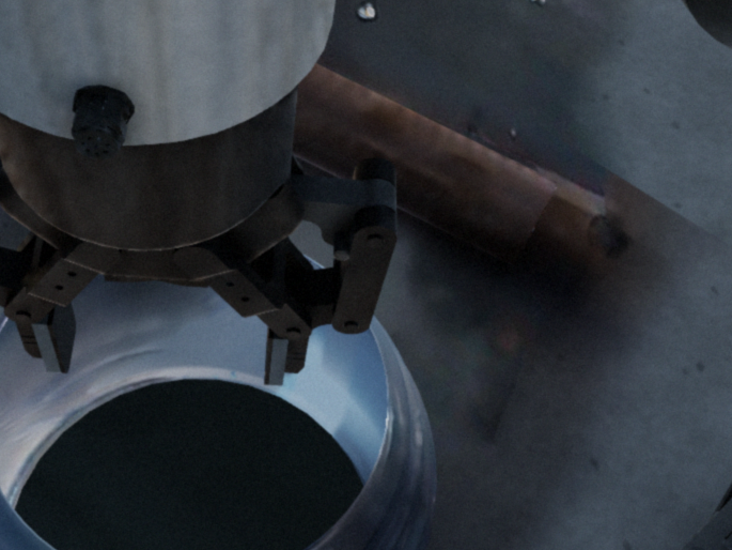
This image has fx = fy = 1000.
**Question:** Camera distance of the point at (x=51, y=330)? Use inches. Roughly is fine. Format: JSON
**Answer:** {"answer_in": 13}

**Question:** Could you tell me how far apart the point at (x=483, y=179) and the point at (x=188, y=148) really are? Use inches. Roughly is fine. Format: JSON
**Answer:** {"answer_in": 26}

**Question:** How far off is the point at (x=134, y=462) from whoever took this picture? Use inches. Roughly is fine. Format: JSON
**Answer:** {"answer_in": 24}

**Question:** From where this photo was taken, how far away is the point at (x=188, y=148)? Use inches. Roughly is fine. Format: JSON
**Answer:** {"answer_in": 8}

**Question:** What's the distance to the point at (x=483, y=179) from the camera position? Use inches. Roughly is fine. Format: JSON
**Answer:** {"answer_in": 34}

